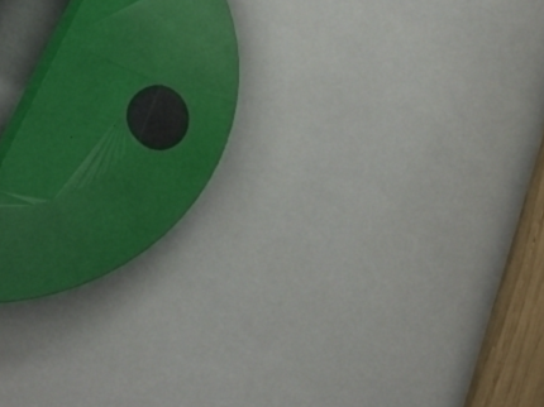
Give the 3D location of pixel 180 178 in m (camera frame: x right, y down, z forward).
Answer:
(-0.013, -0.004, 0.140)

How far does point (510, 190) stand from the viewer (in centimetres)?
16.8

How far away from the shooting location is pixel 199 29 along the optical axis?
0.463ft

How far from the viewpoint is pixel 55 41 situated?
13.4cm

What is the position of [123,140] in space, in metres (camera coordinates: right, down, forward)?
(-0.020, -0.009, 0.134)

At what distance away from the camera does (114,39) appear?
135mm

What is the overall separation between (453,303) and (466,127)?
0.102 feet

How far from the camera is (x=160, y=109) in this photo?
0.136 meters

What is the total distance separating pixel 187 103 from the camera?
0.139 meters

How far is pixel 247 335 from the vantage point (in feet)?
0.504

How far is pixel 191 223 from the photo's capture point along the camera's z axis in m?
0.153
